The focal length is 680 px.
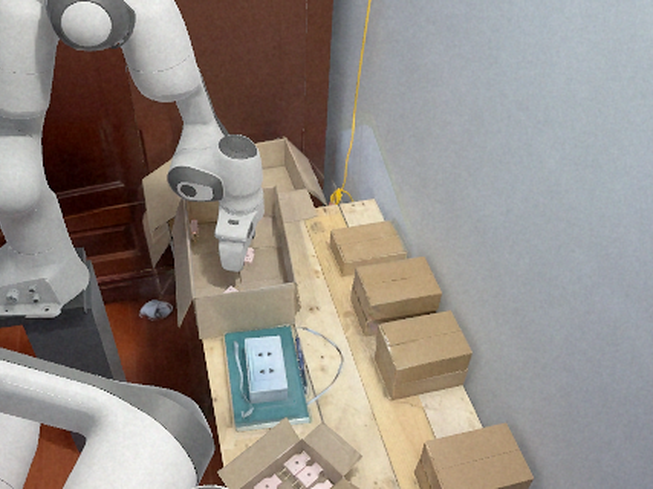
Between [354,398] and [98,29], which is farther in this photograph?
[354,398]

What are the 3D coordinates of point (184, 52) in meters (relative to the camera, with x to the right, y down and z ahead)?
(-0.229, -0.309, 1.086)

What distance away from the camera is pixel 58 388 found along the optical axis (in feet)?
1.74

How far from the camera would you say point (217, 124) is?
4.372ft

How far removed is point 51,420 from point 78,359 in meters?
0.99

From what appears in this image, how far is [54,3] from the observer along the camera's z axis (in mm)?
924

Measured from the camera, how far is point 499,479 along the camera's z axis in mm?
1048

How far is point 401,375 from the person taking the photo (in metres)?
1.20

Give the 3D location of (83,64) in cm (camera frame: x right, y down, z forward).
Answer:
(-54.5, -40.3, 150.5)

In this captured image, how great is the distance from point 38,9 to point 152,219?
2.352 ft

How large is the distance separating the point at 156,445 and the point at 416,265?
903 millimetres

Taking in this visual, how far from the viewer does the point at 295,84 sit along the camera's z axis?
1693 millimetres

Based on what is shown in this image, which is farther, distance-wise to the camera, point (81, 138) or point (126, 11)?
point (81, 138)

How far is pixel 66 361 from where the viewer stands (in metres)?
1.48

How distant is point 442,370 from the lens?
122.8 centimetres

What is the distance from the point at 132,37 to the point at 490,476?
34.24 inches

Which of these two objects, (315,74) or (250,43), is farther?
(315,74)
